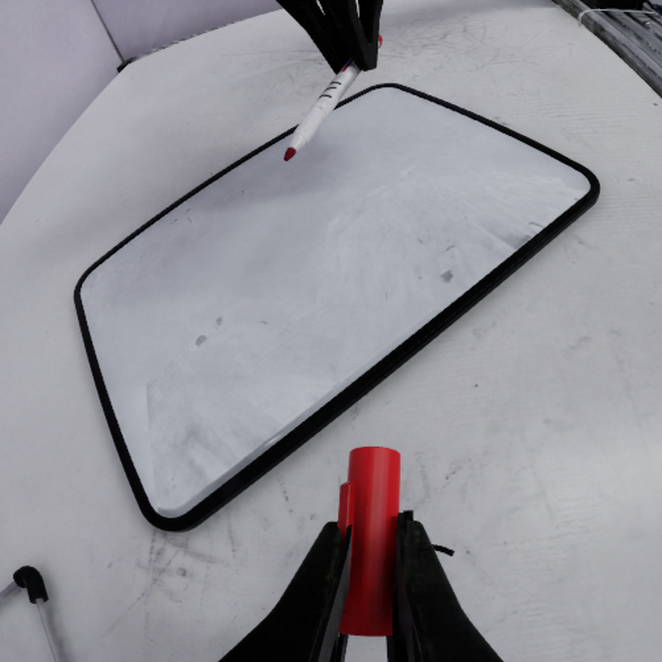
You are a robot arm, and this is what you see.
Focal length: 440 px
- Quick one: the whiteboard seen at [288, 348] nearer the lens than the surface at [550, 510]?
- Nope
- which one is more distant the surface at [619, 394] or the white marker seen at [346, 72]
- The white marker seen at [346, 72] sits farther back.
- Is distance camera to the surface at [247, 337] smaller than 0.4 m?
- Yep
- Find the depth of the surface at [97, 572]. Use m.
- It's roughly 0.173 m from the lens.
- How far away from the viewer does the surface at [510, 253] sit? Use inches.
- Close to 8.0 in.
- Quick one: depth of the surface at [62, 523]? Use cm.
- Looks like 19.2 cm.
